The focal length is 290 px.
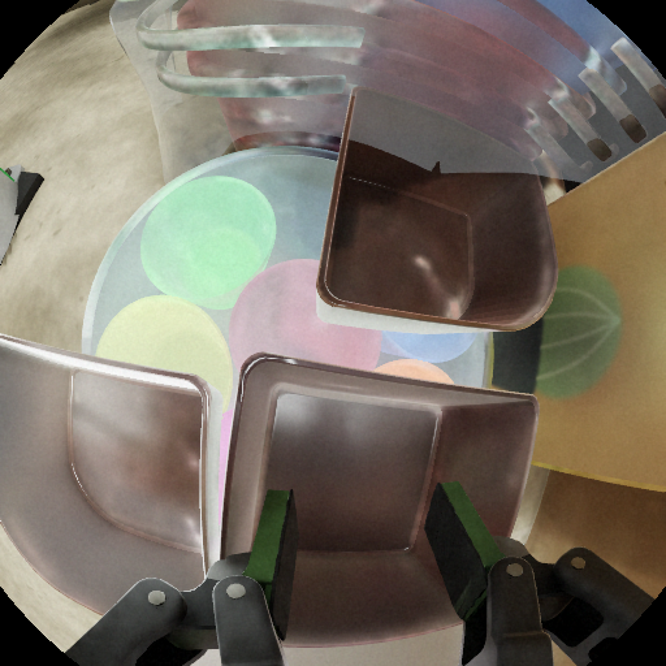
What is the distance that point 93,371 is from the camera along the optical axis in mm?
103

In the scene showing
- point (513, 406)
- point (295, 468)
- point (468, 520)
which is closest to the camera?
point (468, 520)

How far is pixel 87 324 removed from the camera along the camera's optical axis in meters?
0.11

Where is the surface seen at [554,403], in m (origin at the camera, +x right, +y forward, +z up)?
(0.098, 0.099, -0.031)

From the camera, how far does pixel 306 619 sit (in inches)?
2.66

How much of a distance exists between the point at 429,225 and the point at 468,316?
0.183 ft

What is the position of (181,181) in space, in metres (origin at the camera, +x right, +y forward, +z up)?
(-0.082, 0.126, 0.082)

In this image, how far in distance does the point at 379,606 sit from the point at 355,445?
0.248 ft

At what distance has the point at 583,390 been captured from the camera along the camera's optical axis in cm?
8.5

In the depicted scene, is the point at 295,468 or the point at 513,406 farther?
the point at 295,468

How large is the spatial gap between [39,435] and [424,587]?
187 millimetres

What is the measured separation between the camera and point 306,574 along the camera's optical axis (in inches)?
3.75

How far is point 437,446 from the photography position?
0.424 ft

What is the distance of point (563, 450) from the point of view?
85 millimetres

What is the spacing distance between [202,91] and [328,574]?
210mm

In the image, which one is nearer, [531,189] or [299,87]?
[299,87]

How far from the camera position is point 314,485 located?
0.384 feet
